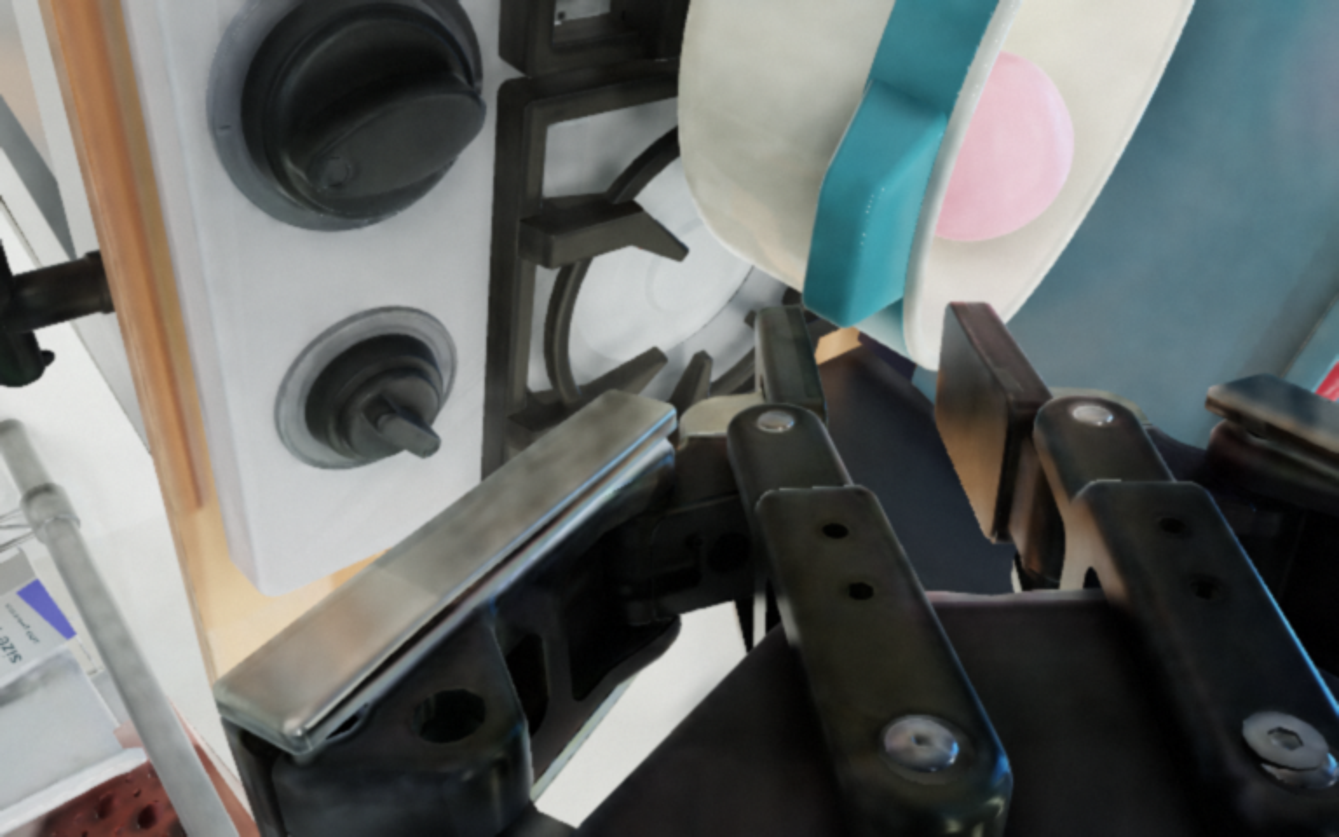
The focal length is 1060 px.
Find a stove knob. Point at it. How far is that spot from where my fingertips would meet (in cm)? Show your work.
Where the fingertips would meet: pixel (869, 350), depth ≈ 17.0 cm
Stove knob: pixel (382, 114), depth ≈ 19.9 cm
Forward = object depth - fingertip depth = 19.9 - 17.0 = 2.9 cm
Right of the fingertips ≈ -8.6 cm
Down from the fingertips ≈ -4.6 cm
Total distance = sqrt(forward^2 + right^2 + down^2) = sqrt(2.9^2 + (-8.6)^2 + (-4.6)^2) = 10.2 cm
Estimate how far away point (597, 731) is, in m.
2.000
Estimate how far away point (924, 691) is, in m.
0.078
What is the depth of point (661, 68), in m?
0.258
